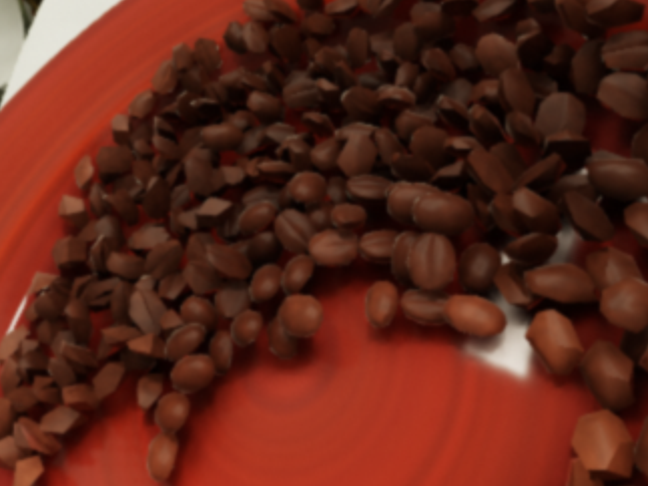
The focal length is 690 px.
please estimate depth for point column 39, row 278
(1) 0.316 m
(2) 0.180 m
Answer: 2
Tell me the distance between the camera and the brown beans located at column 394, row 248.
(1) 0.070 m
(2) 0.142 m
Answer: 2
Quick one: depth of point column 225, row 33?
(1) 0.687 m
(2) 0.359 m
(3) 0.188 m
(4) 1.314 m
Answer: 3
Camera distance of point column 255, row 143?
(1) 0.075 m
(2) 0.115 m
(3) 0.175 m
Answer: 3
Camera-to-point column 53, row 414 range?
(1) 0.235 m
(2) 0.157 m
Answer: 2
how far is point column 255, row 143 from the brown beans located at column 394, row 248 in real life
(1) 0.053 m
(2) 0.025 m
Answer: 1
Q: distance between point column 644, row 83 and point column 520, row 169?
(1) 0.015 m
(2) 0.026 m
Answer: 2
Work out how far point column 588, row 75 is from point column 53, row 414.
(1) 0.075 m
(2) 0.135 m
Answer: 2
